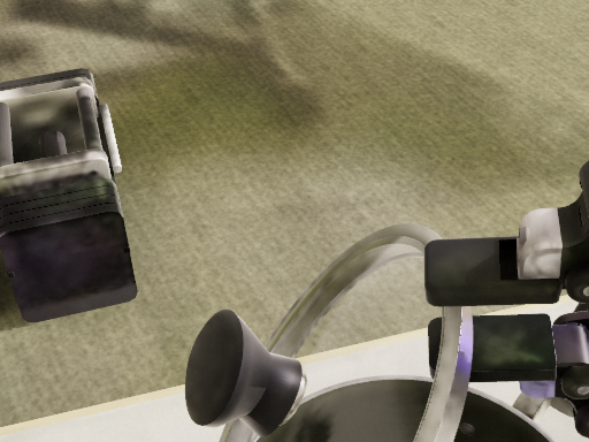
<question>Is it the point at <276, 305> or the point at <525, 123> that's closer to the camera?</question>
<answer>the point at <276, 305></answer>
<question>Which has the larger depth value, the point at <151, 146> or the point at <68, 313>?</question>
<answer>the point at <151, 146></answer>
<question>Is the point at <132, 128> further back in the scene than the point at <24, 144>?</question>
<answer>yes</answer>
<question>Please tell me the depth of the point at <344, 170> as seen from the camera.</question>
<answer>1.35 m</answer>
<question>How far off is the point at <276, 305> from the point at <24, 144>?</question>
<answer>0.42 m</answer>
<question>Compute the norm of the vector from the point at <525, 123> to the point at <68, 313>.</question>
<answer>0.74 m</answer>
